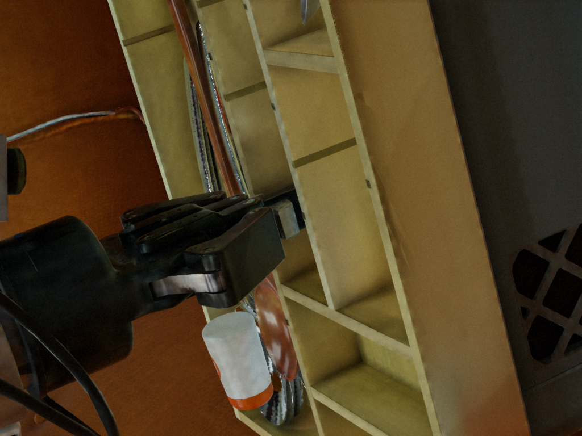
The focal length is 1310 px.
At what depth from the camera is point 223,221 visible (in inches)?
25.15

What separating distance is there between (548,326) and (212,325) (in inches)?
9.62

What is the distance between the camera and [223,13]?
660 mm

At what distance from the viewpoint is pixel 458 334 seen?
57.3cm

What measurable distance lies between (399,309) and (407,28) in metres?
0.145

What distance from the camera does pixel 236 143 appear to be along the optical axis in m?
0.680

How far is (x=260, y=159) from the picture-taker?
0.682 meters

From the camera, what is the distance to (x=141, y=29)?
0.795m

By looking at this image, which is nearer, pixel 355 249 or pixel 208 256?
pixel 208 256

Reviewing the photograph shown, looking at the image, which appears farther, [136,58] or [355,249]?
[136,58]

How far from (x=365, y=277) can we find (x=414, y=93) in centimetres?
12.9

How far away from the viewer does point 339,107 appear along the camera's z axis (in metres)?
0.623

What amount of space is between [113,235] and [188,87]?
144 millimetres

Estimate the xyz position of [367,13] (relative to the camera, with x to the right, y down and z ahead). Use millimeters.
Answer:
(31, -82, 530)

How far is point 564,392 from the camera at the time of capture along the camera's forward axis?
0.634 meters

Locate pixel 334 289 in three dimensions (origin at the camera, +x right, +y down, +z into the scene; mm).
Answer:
(21, 35, 638)

